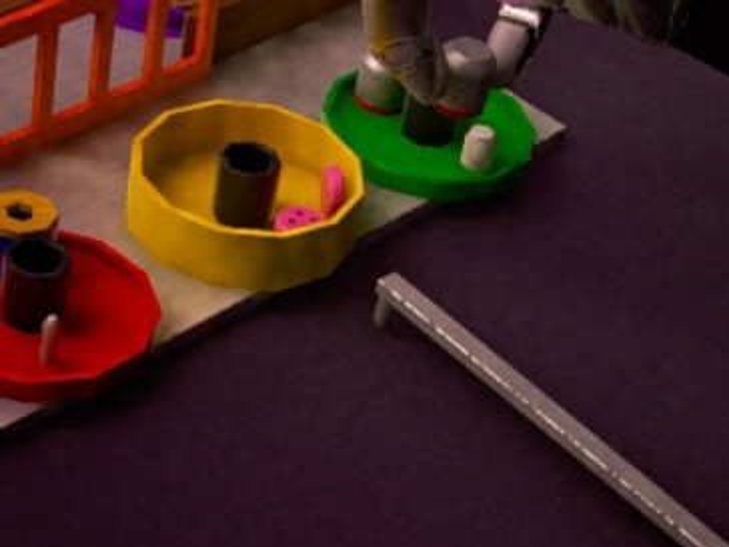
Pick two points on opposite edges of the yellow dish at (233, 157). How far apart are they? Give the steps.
True size ~ 7.4 cm
Edge pixels: (128, 184), (362, 207)
Size in the image = sqrt((362 - 128)**2 + (207 - 184)**2) = 235 px
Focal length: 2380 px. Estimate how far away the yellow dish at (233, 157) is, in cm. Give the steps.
Distance = focal length * true size / size in the image = 2380 * 7.4 / 235 = 74.9 cm
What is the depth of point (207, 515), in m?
0.678
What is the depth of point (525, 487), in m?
0.713
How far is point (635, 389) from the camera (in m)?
0.760
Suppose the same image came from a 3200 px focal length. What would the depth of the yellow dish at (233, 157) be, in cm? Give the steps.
Distance = focal length * true size / size in the image = 3200 * 7.4 / 235 = 100.8 cm
